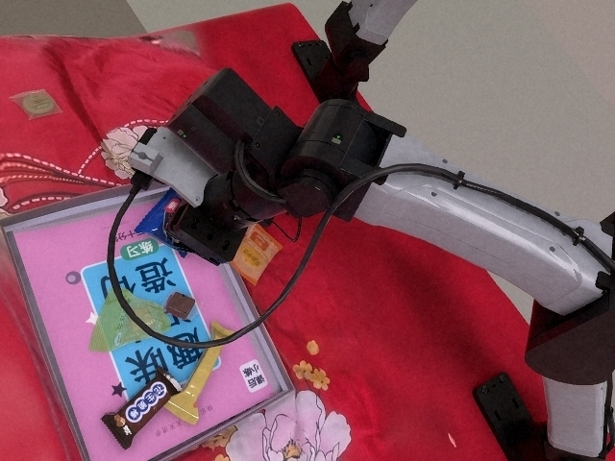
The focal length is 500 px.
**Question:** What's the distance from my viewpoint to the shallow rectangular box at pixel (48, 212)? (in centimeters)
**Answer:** About 58.1 centimeters.

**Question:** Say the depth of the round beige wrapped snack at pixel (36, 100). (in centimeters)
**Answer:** About 62.7 centimeters.

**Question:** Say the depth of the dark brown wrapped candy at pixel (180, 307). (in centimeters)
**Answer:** About 58.7 centimeters.

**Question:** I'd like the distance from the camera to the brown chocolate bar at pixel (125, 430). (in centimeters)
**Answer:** About 51.5 centimeters.

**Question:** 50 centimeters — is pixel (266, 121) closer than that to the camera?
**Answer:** Yes.

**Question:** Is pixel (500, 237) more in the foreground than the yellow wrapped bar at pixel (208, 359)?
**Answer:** Yes.

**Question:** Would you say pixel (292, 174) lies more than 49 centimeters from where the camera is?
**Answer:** No.

